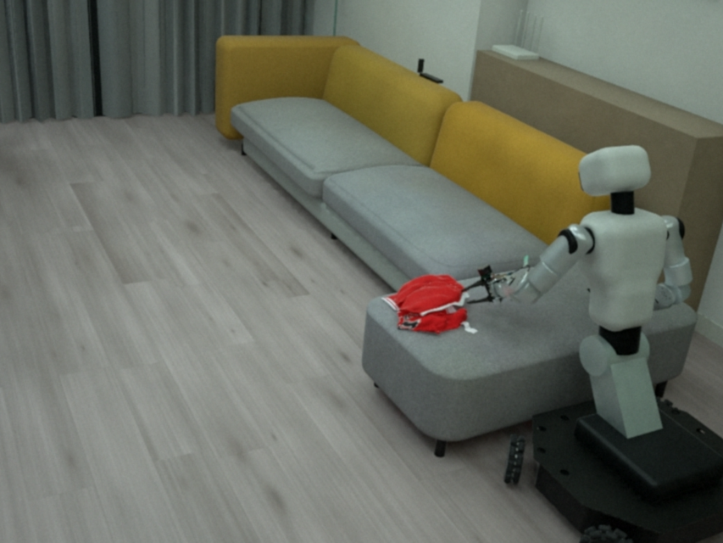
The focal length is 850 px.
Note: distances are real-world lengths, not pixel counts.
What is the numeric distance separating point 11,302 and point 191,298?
0.687 meters

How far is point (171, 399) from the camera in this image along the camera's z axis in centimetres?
287.4

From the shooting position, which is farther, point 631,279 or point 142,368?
point 142,368

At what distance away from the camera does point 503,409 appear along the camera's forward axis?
2660 mm

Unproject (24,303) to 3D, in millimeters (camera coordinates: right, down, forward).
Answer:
(-1318, 124, 3373)

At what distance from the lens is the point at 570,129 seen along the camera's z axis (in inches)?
148.80

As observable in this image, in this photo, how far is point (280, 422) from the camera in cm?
280.6

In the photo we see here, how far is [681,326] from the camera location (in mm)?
2944

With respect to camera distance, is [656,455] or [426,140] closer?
[656,455]

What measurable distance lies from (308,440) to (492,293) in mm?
753

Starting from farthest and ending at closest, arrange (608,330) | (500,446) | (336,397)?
(336,397), (500,446), (608,330)

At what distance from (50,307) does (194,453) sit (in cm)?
109.5

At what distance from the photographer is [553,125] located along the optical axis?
387.8 cm

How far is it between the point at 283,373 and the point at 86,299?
3.063ft

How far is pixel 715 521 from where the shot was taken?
236.5 cm

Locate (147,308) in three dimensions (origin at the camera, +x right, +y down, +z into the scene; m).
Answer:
(-0.849, 0.147, 3.416)

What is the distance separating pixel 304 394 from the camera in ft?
9.706
